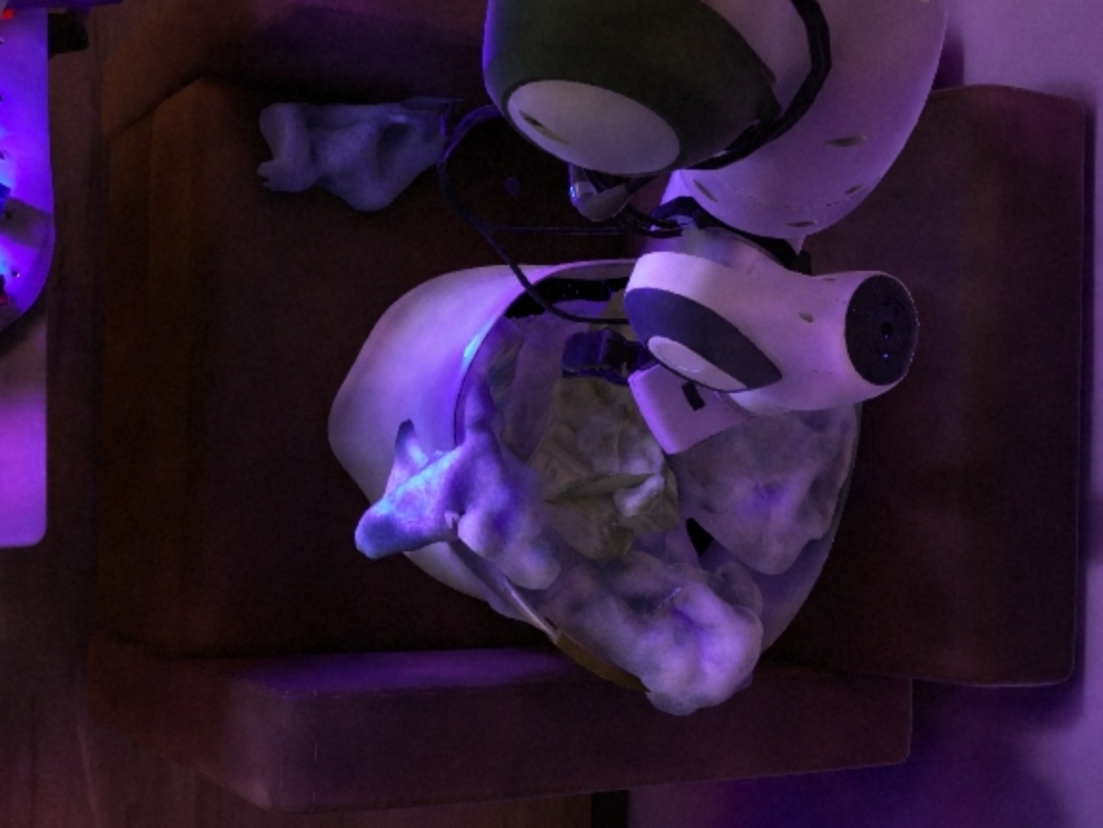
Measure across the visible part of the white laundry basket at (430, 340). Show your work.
Actual size ~ 23.0 cm
Opposite edges: (362, 489), (472, 269)
Size in pixels = sqrt((472 - 362)**2 + (489 - 269)**2) = 246 px
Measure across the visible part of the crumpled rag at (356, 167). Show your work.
Actual size ~ 10.1 cm
Opposite edges: (353, 104), (358, 209)
Size in pixels = sqrt((358 - 353)**2 + (209 - 104)**2) = 105 px
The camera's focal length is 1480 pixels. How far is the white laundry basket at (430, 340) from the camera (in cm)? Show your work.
Distance = focal length * actual size / size in pixels = 1480 * 23.0 / 246 = 138.4 cm
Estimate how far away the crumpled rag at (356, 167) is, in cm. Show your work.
Distance = focal length * actual size / size in pixels = 1480 * 10.1 / 105 = 142.4 cm
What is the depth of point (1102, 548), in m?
1.409
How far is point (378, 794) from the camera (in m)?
1.231
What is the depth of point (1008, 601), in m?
1.375
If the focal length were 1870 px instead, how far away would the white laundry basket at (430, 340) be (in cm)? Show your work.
Distance = focal length * actual size / size in pixels = 1870 * 23.0 / 246 = 174.8 cm
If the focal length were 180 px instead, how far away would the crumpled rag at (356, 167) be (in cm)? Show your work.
Distance = focal length * actual size / size in pixels = 180 * 10.1 / 105 = 17.3 cm
